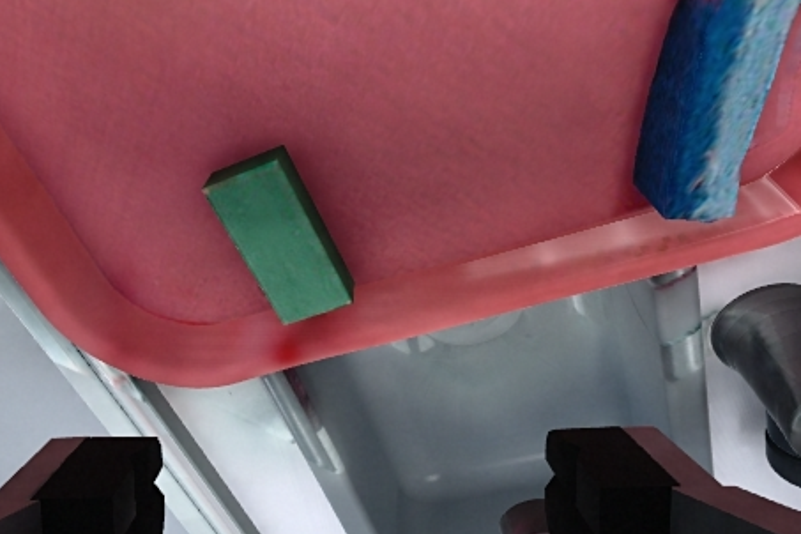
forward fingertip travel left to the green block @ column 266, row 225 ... 108mm
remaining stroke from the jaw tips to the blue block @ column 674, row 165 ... 83mm
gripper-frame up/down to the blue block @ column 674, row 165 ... up: 44mm
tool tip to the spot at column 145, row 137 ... 143mm
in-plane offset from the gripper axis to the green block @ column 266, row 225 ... left: 28mm / up: 23mm
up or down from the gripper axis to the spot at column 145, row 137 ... up
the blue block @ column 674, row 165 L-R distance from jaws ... right: 96mm
